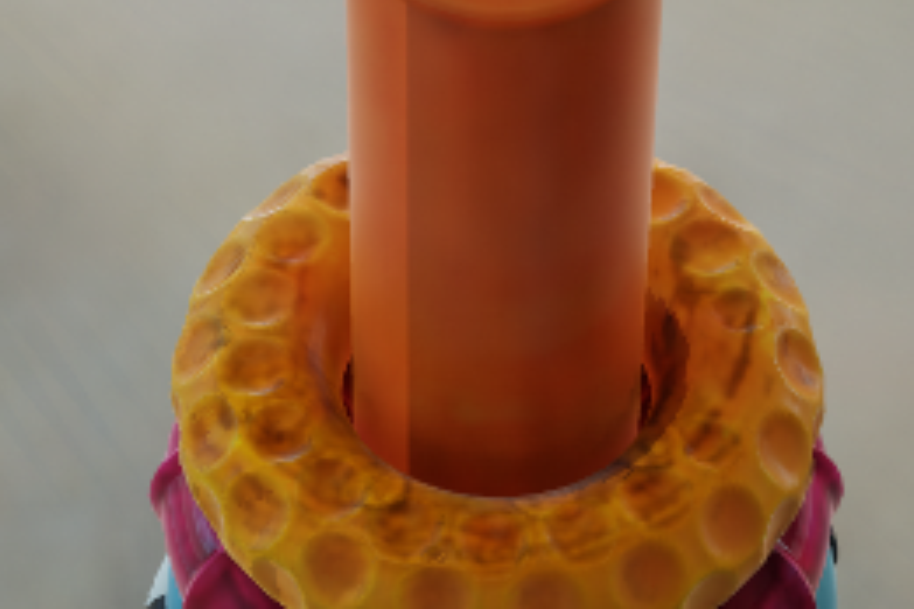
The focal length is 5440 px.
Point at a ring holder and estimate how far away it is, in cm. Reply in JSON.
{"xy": [530, 162], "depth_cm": 67.9}
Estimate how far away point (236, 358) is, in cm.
74.1
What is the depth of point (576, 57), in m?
0.665
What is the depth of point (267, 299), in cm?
74.7
